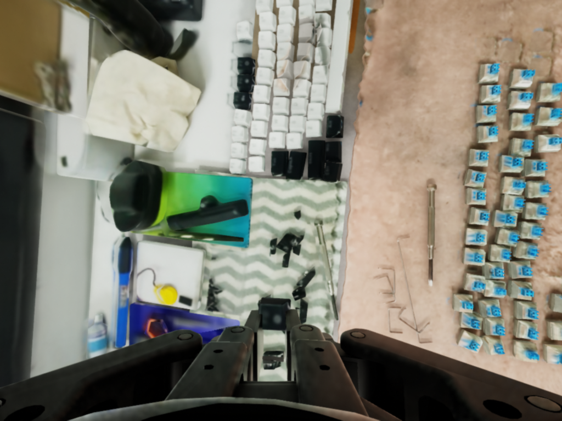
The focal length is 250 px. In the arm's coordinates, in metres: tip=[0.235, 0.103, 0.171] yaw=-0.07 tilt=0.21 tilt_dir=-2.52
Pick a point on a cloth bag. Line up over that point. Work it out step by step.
Cloth bag: at (142, 97)
Spot straight below the gripper: (296, 274)
Gap right in the image: about -0.144 m
Gap up in the image: about 0.171 m
Image right, in the arm's axes = (cos(yaw), sin(yaw)) = (cos(-0.07), sin(-0.07)) = (0.998, -0.070)
Image up, in the arm's axes = (-sin(yaw), cos(yaw)) = (0.070, 0.998)
Move = gap right * image right + gap up * image up = -0.144 * (0.998, -0.070) + 0.171 * (0.070, 0.998) = (-0.132, 0.181) m
New position = tip + move = (0.235, 0.103) + (-0.132, 0.181) = (0.103, 0.284) m
Distance to move = sqrt((-0.132)^2 + 0.181^2) = 0.224 m
Lined up before moving (within 0.02 m)? 0.224 >= 0.02, so no
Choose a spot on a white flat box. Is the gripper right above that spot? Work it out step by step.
White flat box: at (183, 270)
Spot straight below the gripper: (296, 274)
Gap right in the image: about -0.119 m
Gap up in the image: about 0.001 m
Image right, in the arm's axes = (cos(yaw), sin(yaw)) = (cos(-0.07), sin(-0.07)) = (0.998, -0.070)
Image up, in the arm's axes = (-sin(yaw), cos(yaw)) = (0.070, 0.998)
Move = gap right * image right + gap up * image up = -0.119 * (0.998, -0.070) + 0.001 * (0.070, 0.998) = (-0.119, 0.009) m
New position = tip + move = (0.235, 0.103) + (-0.119, 0.009) = (0.116, 0.112) m
Distance to move = sqrt((-0.119)^2 + 0.009^2) = 0.119 m
Lined up (within 0.02 m)? 0.119 >= 0.02, so no
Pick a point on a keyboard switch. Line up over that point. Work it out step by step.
Keyboard switch: at (481, 112)
Spot straight below the gripper: (296, 274)
Gap right in the image: about 0.160 m
Gap up in the image: about 0.150 m
Image right, in the arm's axes = (cos(yaw), sin(yaw)) = (cos(-0.07), sin(-0.07)) = (0.998, -0.070)
Image up, in the arm's axes = (-sin(yaw), cos(yaw)) = (0.070, 0.998)
Move = gap right * image right + gap up * image up = 0.160 * (0.998, -0.070) + 0.150 * (0.070, 0.998) = (0.170, 0.139) m
New position = tip + move = (0.235, 0.103) + (0.170, 0.139) = (0.405, 0.242) m
Distance to move = sqrt(0.170^2 + 0.139^2) = 0.220 m
Lined up before moving (within 0.02 m)? 0.220 >= 0.02, so no
